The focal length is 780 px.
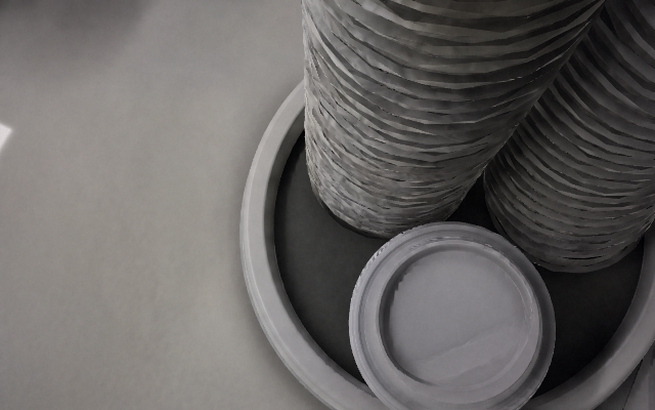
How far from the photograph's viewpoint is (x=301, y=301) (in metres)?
0.406

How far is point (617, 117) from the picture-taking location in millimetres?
266

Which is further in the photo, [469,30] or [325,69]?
[325,69]

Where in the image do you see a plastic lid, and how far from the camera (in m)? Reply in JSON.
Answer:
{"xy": [497, 340], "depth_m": 0.335}

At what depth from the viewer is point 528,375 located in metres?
0.339

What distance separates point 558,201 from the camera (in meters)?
0.338

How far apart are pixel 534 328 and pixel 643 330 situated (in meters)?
0.085

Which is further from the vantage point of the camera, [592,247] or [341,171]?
[592,247]

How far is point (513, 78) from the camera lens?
0.207 metres

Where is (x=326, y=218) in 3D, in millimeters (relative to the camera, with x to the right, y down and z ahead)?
(0, 7, 416)

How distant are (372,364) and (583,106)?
0.145m

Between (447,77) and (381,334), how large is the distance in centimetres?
15.5

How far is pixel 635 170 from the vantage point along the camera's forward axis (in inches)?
11.62

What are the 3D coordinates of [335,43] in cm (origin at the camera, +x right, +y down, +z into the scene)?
(0.2, -4.5, 22.1)

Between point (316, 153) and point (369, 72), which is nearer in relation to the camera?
point (369, 72)

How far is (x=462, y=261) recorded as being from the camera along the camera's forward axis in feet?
1.135

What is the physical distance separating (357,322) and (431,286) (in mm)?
36

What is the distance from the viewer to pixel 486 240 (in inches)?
13.93
